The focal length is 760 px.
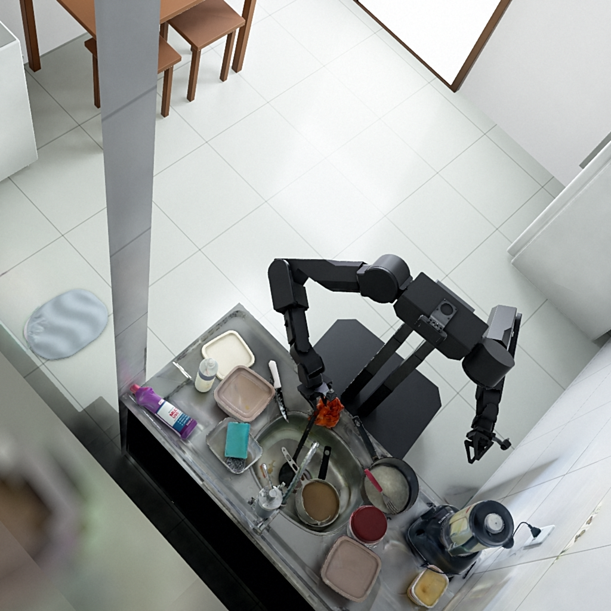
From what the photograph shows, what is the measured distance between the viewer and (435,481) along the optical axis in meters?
3.488

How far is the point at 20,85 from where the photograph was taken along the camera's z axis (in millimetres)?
3148

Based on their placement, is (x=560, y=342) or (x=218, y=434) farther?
(x=560, y=342)

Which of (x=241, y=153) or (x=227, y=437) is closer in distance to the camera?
(x=227, y=437)

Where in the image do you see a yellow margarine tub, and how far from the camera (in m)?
(428,591), 2.374 m

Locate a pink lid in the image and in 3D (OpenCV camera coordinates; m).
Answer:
(240, 401), at (-0.215, 0.314, 2.487)

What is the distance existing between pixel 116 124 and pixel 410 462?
2617 millimetres

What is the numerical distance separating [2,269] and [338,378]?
1.600 meters

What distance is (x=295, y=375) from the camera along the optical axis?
2658 millimetres

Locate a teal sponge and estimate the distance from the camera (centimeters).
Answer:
(241, 444), 244.6 centimeters

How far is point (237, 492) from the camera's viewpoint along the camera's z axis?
244.5 centimetres

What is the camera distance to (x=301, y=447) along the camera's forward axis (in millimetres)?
2612

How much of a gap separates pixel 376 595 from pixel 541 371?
1.846 metres

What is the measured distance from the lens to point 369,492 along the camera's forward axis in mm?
2539

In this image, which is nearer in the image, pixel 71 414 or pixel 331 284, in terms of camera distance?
pixel 331 284

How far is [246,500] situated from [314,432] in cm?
37.0

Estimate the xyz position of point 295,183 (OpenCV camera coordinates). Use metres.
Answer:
(-0.052, -0.645, 4.003)

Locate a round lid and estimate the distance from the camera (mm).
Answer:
[373, 529], 2389 mm

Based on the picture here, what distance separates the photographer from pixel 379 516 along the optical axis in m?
2.414

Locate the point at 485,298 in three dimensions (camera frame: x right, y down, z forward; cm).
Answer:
(94.3, -3.9, 396.9)

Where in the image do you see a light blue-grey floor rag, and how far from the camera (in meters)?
[59,341], 3.349 meters

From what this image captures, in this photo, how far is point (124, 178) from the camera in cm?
137.9
